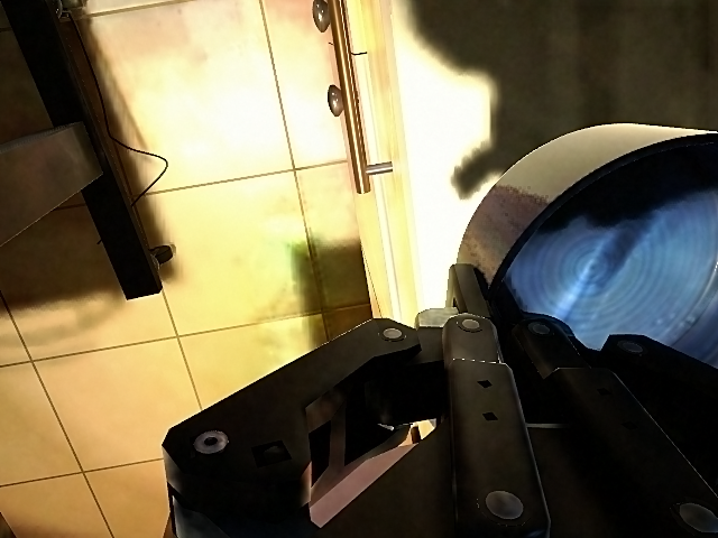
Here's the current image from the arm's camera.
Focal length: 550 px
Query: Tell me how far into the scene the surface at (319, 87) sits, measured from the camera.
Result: 113.5 centimetres.
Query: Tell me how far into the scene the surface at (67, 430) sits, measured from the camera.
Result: 142.1 centimetres.
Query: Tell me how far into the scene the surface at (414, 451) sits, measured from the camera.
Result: 9.2 centimetres.
